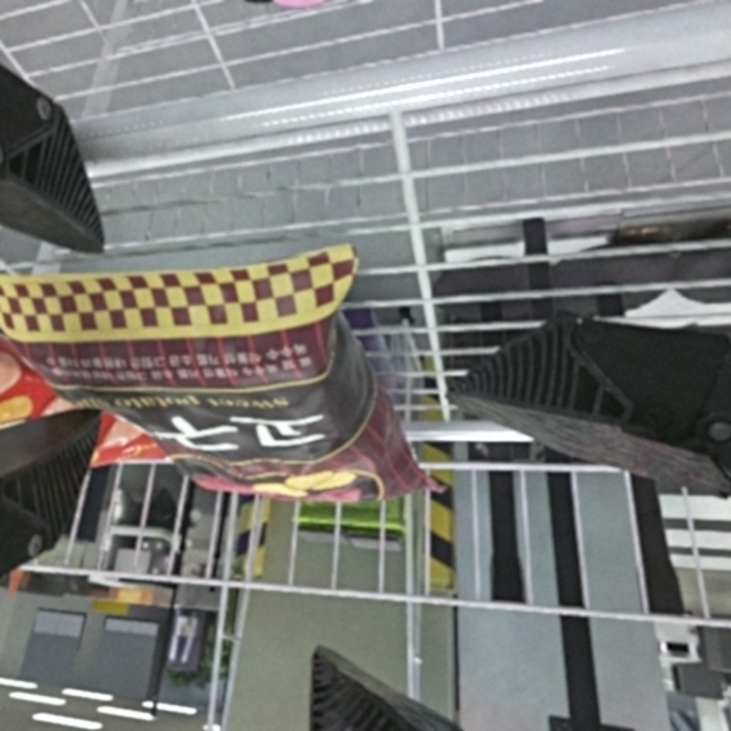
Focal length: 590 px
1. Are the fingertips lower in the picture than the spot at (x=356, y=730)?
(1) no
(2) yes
1
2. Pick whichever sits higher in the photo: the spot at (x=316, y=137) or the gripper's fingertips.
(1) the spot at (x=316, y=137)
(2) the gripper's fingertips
1
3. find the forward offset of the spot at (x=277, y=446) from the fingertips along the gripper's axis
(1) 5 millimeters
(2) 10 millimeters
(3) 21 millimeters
3
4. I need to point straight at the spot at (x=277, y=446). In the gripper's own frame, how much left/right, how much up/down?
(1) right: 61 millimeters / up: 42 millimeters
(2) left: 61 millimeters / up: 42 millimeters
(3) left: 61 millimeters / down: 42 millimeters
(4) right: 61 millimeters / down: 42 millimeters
4
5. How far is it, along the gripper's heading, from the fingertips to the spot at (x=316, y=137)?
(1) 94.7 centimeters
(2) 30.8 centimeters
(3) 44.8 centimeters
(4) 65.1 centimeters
2
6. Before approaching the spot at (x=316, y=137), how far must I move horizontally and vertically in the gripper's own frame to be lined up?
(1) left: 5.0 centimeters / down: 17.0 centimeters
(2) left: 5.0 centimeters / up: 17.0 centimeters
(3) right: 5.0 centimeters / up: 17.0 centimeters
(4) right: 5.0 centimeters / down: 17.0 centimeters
3
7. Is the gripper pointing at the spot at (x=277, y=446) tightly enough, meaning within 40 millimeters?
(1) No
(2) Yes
1
